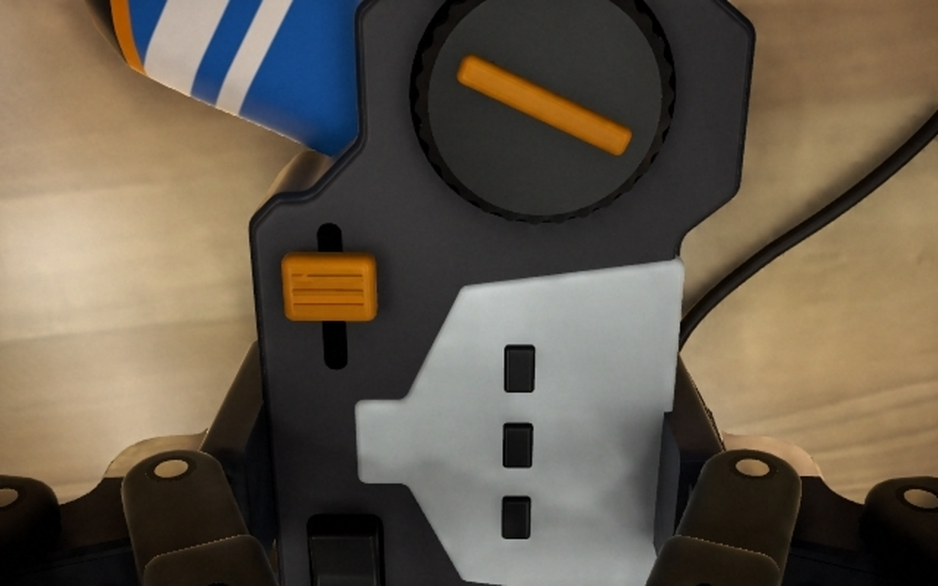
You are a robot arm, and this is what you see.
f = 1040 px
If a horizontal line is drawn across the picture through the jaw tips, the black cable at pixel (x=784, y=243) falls above it.
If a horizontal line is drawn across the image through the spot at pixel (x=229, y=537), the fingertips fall above it.
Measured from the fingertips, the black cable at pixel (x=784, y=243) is 6 centimetres away.
